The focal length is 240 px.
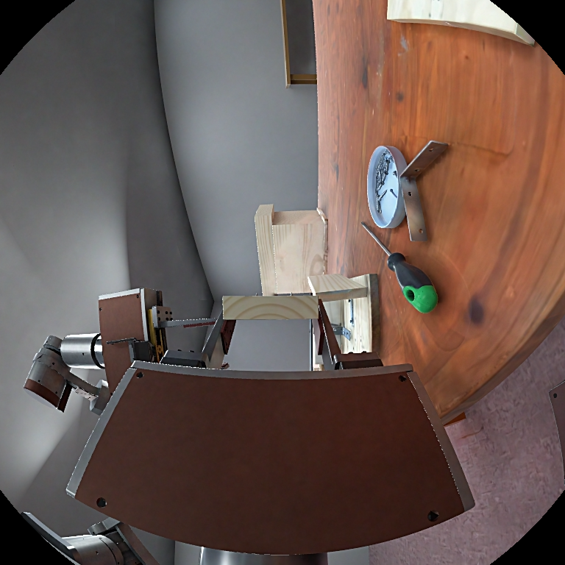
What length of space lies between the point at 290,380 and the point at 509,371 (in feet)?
0.495

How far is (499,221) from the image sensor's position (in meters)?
0.096

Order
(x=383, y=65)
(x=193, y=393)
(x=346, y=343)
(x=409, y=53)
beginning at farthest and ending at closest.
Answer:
1. (x=346, y=343)
2. (x=383, y=65)
3. (x=409, y=53)
4. (x=193, y=393)

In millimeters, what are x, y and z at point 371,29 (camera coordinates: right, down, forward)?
(114, -321, 169)

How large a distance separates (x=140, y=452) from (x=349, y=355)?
4.38 inches

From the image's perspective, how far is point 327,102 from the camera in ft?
1.614

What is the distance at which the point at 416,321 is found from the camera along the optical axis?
8.34 inches

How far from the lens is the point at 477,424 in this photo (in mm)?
804

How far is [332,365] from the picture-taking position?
0.127 m

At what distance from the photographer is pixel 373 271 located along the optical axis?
33.6cm

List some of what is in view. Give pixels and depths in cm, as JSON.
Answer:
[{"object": "white screw bowl", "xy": [393, 208], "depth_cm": 24.5}, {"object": "small pine board", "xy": [235, 310], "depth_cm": 15.3}]

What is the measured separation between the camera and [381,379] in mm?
103

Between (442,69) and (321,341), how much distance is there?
228 millimetres

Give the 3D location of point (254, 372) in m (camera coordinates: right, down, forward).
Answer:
(-0.013, 0.043, 0.110)

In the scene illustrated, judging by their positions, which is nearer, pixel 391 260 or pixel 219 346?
pixel 219 346

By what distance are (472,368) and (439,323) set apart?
0.177 ft

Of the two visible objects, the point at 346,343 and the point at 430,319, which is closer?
the point at 430,319

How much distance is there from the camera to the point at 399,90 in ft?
0.563
